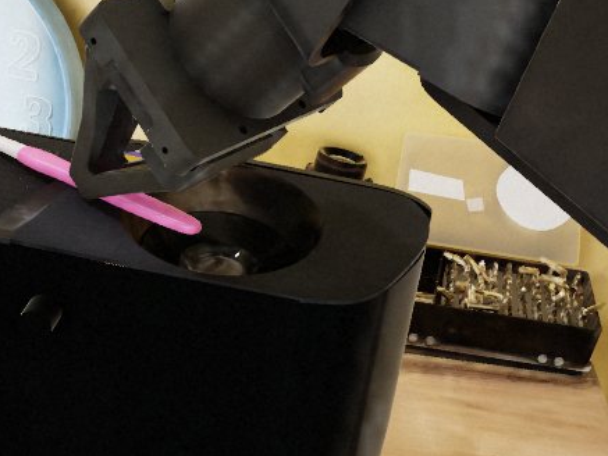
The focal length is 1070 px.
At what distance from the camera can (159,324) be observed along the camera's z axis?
0.438 m

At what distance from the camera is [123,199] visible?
1.479 ft

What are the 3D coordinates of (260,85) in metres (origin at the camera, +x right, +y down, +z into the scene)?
(-0.015, -0.050, 0.376)

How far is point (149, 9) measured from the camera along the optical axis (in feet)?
1.255

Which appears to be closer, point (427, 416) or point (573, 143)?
point (573, 143)

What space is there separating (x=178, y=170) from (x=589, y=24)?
15.0cm

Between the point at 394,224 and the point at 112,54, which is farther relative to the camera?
the point at 394,224

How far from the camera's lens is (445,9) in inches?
12.59

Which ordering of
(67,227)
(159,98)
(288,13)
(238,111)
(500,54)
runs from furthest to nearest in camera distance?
(67,227), (238,111), (159,98), (288,13), (500,54)

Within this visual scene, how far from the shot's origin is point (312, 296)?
0.425m

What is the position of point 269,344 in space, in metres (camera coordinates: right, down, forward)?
(-0.014, 0.047, 0.436)

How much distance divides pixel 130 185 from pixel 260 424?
0.379ft

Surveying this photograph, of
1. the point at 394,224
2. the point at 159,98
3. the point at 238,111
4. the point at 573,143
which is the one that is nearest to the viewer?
the point at 573,143

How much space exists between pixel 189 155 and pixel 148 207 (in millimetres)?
89

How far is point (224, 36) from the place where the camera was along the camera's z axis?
36.7 centimetres

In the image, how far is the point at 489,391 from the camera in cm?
77.7

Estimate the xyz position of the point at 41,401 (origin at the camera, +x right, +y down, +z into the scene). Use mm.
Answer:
(-113, 75, 465)

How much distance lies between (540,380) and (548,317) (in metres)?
0.048

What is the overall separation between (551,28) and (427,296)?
1.778ft

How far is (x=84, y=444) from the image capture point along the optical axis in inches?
18.64

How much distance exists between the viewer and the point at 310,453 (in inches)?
18.23

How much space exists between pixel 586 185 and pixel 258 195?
0.230m

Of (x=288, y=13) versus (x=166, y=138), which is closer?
(x=288, y=13)
